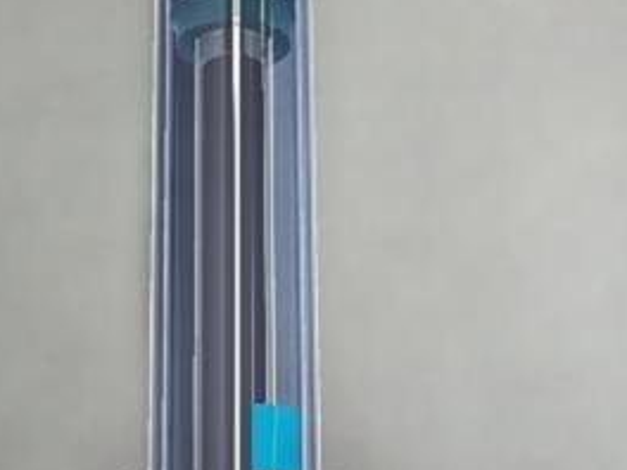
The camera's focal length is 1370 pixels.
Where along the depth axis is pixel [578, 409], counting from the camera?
5.0 inches.
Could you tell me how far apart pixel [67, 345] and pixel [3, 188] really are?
0.6 inches.
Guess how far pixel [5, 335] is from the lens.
4.9 inches.
